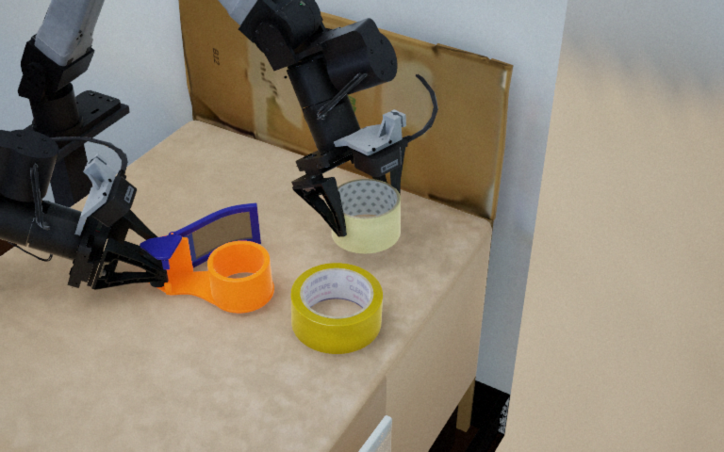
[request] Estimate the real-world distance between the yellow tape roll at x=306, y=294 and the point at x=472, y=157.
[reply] 29.4 cm
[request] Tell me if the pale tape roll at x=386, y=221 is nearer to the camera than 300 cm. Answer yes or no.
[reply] Yes
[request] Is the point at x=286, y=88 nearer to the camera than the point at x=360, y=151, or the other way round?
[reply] The point at x=360, y=151
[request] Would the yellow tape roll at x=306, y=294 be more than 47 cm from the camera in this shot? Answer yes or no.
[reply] Yes
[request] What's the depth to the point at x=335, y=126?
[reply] 109.9 cm
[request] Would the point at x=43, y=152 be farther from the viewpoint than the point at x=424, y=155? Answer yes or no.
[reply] No
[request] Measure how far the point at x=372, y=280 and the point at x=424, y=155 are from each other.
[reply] 24.4 cm
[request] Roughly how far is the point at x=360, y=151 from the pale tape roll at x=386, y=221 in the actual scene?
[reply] 10.8 cm
